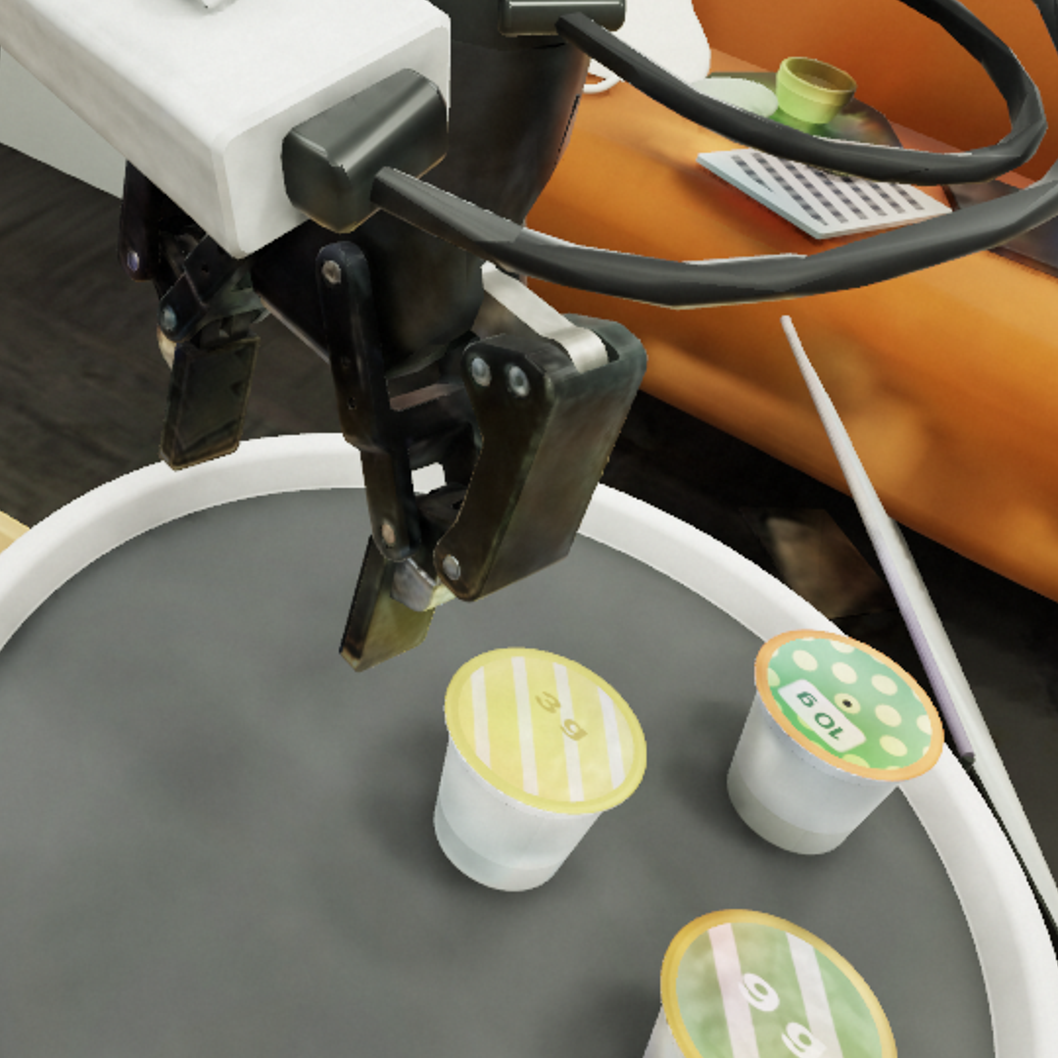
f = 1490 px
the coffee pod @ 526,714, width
approximately 5.9 centimeters
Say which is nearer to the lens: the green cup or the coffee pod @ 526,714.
the coffee pod
